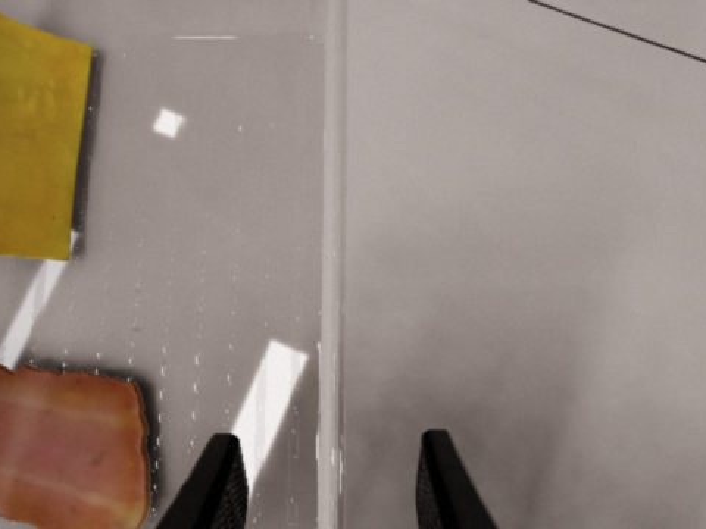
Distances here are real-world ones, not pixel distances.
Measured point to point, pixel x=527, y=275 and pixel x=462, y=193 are 3.6 centimeters apart.
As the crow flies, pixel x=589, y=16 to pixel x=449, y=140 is 7.2 centimeters.
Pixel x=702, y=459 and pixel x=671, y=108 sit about 12.1 centimeters from each other.
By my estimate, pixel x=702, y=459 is 14.8 centimeters from the camera.
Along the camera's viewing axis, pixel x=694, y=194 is 16.1 centimeters out.
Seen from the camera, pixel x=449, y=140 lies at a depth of 16.5 centimeters.
